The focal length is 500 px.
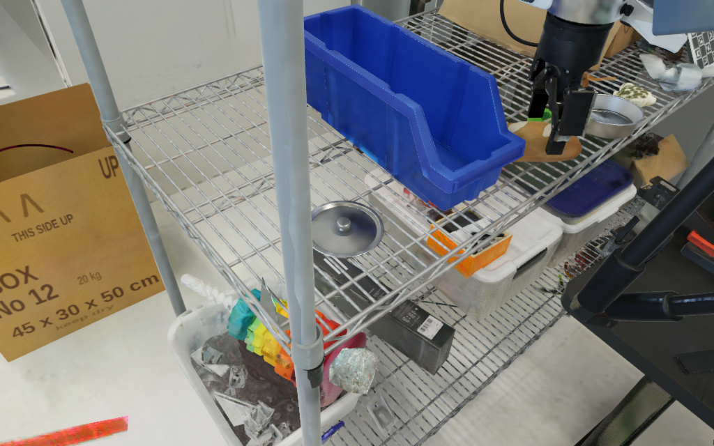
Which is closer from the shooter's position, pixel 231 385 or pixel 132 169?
pixel 132 169

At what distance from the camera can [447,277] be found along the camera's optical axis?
48.07 inches

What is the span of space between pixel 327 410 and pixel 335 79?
0.585 m

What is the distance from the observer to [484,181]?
0.646 meters

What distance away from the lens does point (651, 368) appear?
454 millimetres

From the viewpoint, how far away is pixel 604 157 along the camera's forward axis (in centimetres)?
77.6

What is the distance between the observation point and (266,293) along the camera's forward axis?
0.547 meters

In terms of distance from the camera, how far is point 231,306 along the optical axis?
991 millimetres

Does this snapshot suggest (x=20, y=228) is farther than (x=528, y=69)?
Yes

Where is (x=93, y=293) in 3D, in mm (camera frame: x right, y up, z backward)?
(-673, -179, -1281)

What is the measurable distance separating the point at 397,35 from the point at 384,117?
168mm

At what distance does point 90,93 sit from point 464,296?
1060mm

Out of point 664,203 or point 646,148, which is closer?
point 664,203

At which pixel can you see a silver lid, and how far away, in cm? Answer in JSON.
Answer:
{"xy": [332, 237], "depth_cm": 59.8}

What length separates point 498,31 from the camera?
3.308 feet

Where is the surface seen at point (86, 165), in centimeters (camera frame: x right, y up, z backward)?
(-58.4, 12.4, -108.4)

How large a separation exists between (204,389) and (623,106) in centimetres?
87.9

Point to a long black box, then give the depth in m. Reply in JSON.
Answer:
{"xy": [426, 337], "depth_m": 1.058}

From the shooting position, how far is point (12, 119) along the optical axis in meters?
1.199
